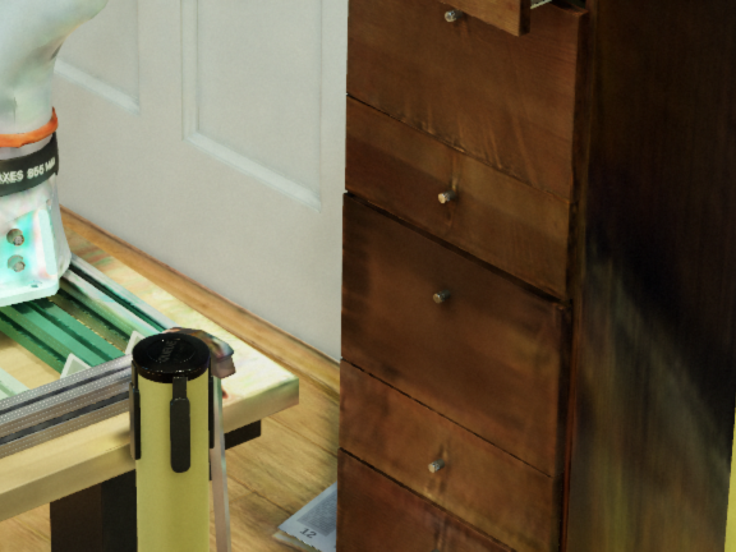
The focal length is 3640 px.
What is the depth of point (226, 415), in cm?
353.5
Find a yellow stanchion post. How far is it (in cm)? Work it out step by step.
Position in the image: (179, 469)
Edge pixels: (130, 442), (214, 442)
Size in pixels = 214 − 130 = 84 px
Real size ≈ 7.3 cm
Distance = focal length × real size ÷ size in pixels = 3640 × 7.3 ÷ 84 = 316.3 cm
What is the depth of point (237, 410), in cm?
354.1
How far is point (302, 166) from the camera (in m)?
4.943
